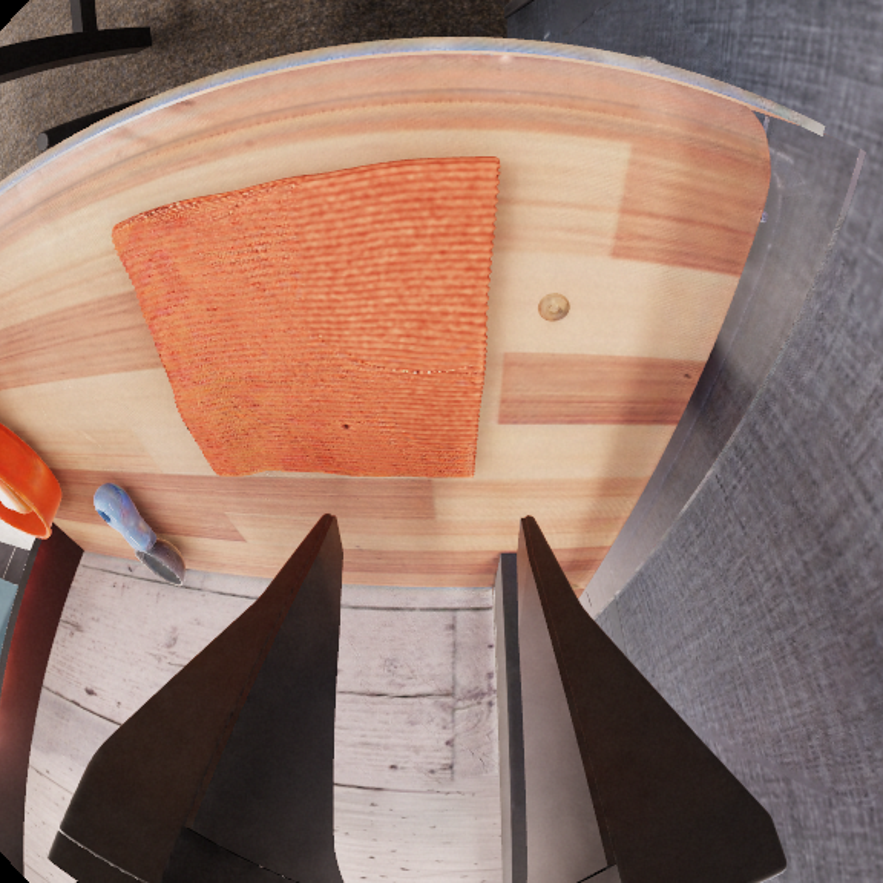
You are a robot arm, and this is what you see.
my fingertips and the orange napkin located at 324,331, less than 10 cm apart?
Yes
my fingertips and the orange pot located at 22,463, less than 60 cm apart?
Yes
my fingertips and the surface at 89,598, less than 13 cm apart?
No
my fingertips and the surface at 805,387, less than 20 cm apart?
Yes
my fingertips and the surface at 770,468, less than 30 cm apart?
Yes
